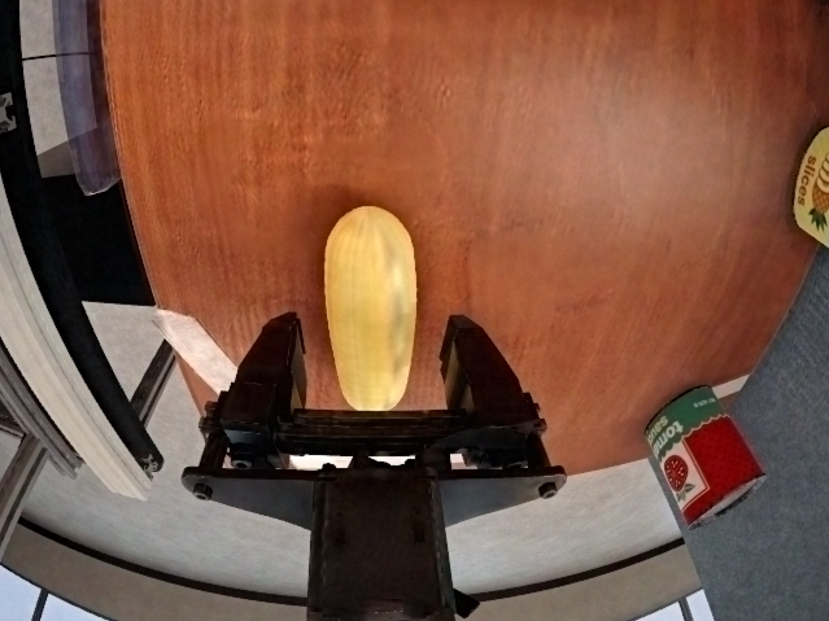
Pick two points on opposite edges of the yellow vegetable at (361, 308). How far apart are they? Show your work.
Actual span ≈ 2.9 cm
Opposite edges: (327, 308), (416, 308)
Span in pixels = 416 - 327 = 89 px
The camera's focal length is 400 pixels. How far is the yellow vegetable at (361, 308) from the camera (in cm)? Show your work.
Distance from the camera = focal length * actual span / span in pixels = 400 * 2.9 / 89 = 13.0 cm
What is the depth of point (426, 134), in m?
0.124
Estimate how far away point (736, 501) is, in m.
0.156
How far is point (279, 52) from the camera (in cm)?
10.9
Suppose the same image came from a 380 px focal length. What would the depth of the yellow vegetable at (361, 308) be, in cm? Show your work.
Distance from the camera = focal length * actual span / span in pixels = 380 * 2.9 / 89 = 12.4 cm
